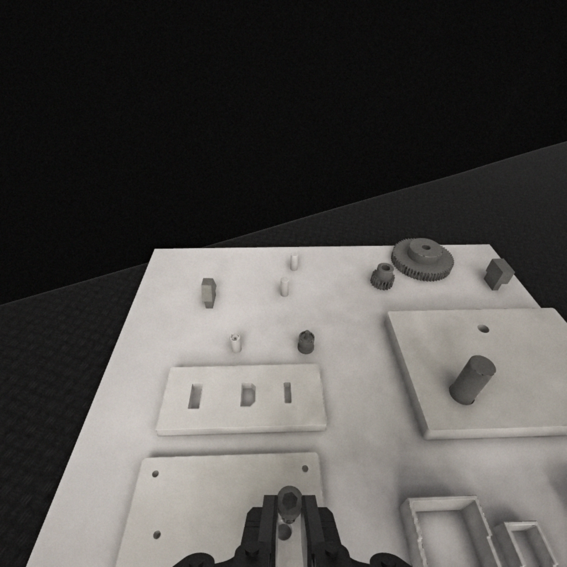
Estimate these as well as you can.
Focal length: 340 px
the grey peg @ [467, 391] depth:
8.7 in
the grey block @ [210, 288] vs the dark grey fastener @ [287, 496] nearer:
The dark grey fastener
3D dist pixel [517, 196] to the grey block @ [210, 288]:
18.3 in
closer: pixel [517, 196] or pixel [39, 492]:
Pixel [39, 492]
sensor-to-pixel [274, 350] distance:
10.9 in
pixel [488, 428] distance from viewpoint:
8.6 in
distance the grey peg @ [467, 391] to the dark grey fastener @ [287, 496]:
5.4 in
